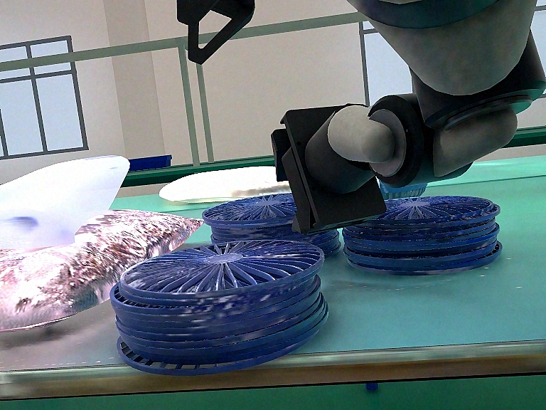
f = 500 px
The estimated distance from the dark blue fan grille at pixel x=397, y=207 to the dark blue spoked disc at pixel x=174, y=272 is 25.7 cm.
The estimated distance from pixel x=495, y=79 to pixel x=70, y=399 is 194.9 cm.
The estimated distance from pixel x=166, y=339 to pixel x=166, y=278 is 4.8 cm.
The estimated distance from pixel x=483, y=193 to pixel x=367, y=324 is 60.9 cm.
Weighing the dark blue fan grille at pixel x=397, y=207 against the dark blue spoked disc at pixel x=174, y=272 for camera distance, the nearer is the dark blue spoked disc.
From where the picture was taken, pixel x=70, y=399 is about 181.8 cm away.
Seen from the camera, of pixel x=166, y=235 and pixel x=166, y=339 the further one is pixel x=166, y=235.
